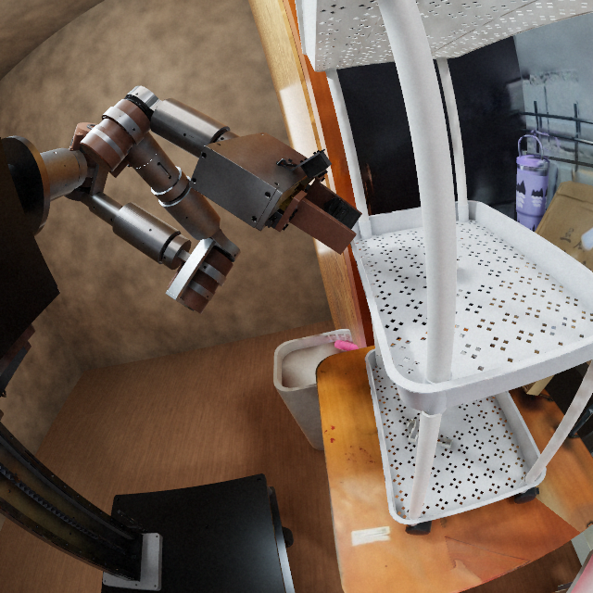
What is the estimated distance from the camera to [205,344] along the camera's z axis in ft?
6.602

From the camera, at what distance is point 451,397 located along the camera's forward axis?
6.99 inches

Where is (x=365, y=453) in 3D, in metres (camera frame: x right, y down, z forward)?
(0.123, 0.279, 0.484)

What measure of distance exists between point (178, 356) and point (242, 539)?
5.289 feet

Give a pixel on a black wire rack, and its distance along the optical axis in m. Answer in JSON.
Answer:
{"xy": [547, 115], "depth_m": 0.446}

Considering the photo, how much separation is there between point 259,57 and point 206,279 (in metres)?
1.339

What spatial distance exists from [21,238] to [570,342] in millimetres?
591

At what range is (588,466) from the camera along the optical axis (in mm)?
284

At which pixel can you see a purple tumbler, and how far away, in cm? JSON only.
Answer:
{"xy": [529, 198], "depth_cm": 55.1}

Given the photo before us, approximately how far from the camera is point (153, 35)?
3.477 ft

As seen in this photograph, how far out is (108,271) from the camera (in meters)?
1.711

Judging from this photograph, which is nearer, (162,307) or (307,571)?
(307,571)

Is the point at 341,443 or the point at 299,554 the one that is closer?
the point at 341,443

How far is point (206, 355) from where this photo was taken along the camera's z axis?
194.3 cm

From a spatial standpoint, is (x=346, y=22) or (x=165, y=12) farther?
(x=165, y=12)

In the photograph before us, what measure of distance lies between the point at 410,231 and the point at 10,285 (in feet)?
1.852

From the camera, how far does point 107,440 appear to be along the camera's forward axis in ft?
4.614

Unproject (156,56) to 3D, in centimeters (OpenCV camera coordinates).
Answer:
(-73.4, -125.7, 112.5)

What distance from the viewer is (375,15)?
0.533 ft
